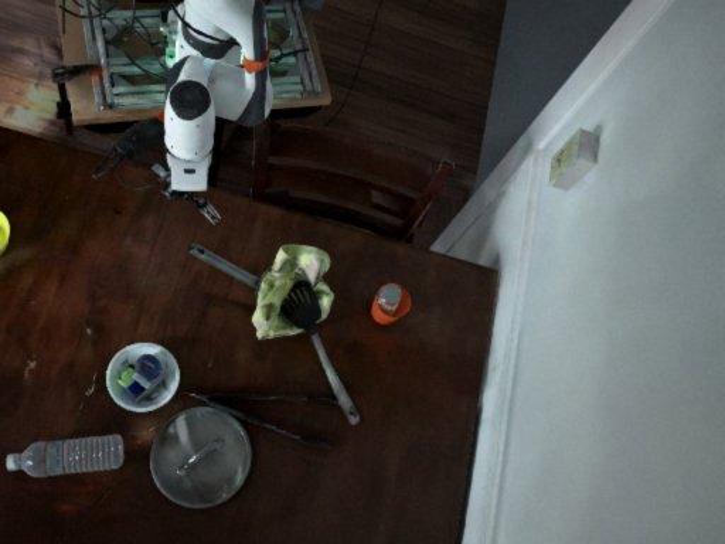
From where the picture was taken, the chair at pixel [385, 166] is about 1.62 m away.
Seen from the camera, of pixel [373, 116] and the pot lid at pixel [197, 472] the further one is pixel [373, 116].
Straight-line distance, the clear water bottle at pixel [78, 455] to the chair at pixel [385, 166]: 0.85 m.
